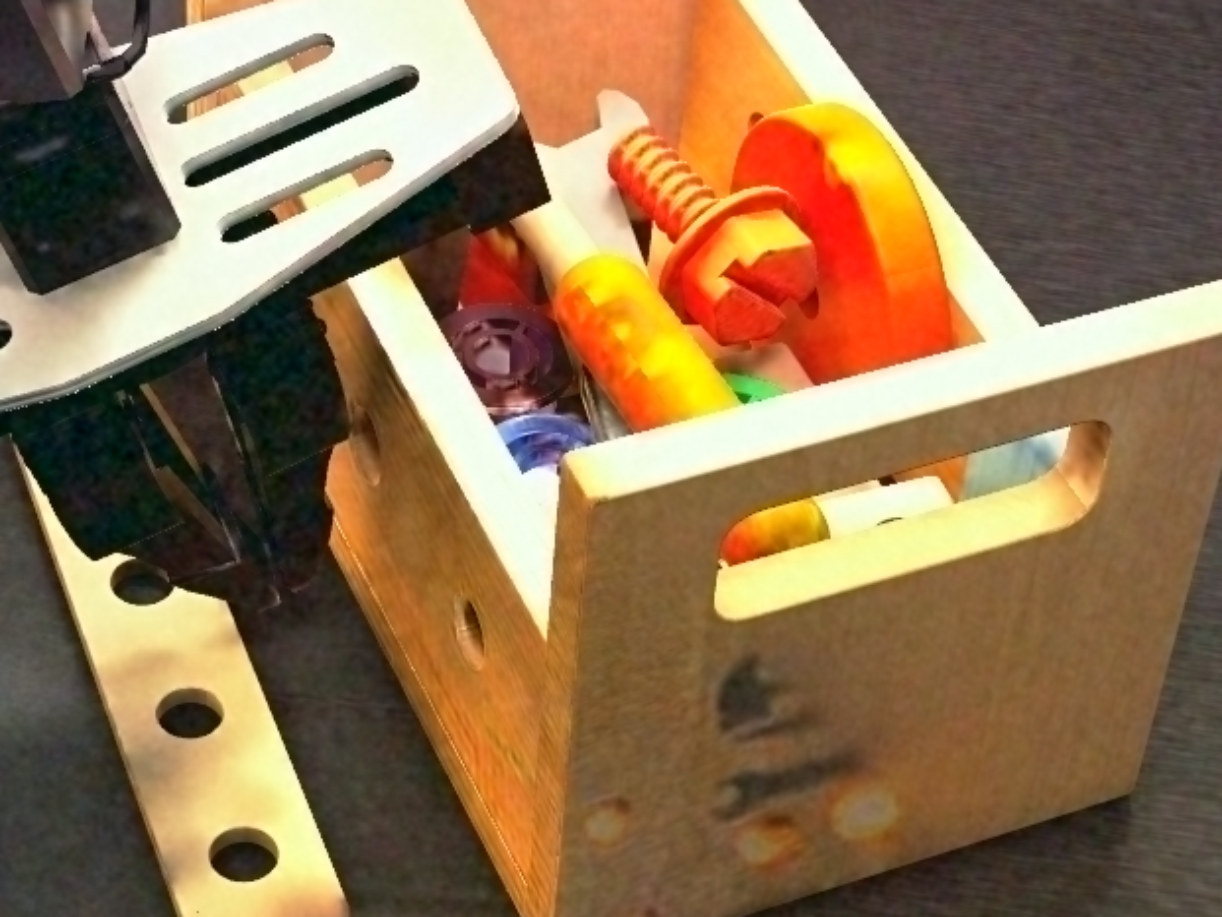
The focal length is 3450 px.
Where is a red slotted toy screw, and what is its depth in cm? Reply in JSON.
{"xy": [740, 274], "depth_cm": 68.2}
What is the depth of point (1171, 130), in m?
0.828
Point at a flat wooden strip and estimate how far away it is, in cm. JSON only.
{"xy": [256, 803], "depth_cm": 65.8}
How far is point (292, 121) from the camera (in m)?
0.594
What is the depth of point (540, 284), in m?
0.715
